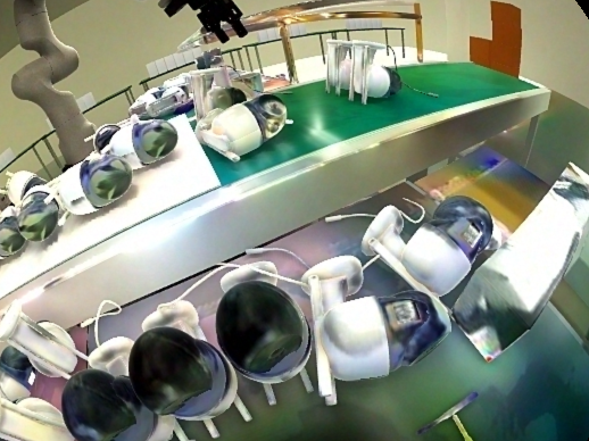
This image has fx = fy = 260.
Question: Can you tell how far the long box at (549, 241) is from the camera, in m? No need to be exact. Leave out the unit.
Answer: 0.23

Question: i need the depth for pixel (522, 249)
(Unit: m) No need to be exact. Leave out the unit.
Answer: 0.23

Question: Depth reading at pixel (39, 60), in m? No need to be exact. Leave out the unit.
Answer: 0.40

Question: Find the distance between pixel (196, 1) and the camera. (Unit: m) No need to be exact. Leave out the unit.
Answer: 0.39

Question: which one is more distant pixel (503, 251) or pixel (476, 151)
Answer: pixel (476, 151)

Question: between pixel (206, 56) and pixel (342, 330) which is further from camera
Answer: pixel (206, 56)

